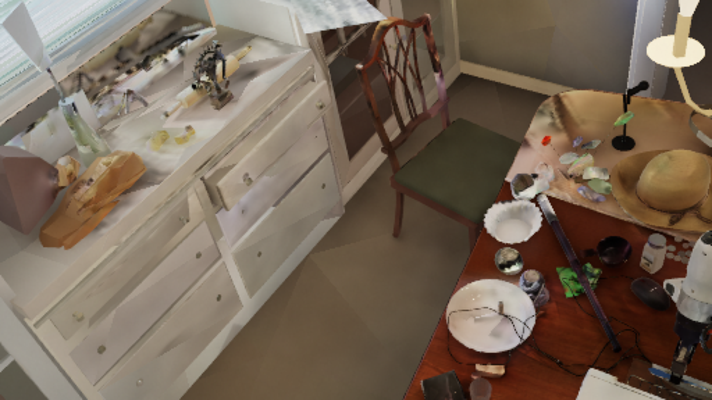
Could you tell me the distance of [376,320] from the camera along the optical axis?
9.570ft

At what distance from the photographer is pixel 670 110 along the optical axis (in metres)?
2.348

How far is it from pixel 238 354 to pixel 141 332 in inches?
20.05

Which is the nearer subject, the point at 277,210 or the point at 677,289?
the point at 677,289

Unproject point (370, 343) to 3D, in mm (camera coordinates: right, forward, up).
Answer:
(56, 2844, -551)

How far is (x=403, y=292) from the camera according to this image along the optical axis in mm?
2992

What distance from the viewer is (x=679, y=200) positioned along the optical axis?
6.525 ft

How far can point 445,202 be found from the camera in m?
2.690

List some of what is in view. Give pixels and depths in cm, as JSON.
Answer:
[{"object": "long dark rod", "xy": [607, 327], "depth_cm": 179.9}, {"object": "spice jar", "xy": [647, 263], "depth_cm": 191.3}, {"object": "white plate", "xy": [479, 331], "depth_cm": 187.8}, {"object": "side chair", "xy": [483, 156], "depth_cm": 281.8}, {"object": "black container", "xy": [612, 247], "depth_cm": 199.0}, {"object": "white fluted container", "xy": [498, 221], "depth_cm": 212.0}]

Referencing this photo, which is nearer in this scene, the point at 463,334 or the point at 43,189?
the point at 463,334

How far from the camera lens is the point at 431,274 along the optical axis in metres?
3.035

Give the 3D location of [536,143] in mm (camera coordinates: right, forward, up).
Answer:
(566, 2334, 177)

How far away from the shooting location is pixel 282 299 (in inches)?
120.49

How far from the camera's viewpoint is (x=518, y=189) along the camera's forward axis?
2.144 metres

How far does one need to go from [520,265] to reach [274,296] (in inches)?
54.23

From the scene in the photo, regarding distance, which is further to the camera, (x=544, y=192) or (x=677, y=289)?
(x=544, y=192)

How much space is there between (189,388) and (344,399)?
0.604 metres

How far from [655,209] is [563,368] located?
0.571 meters
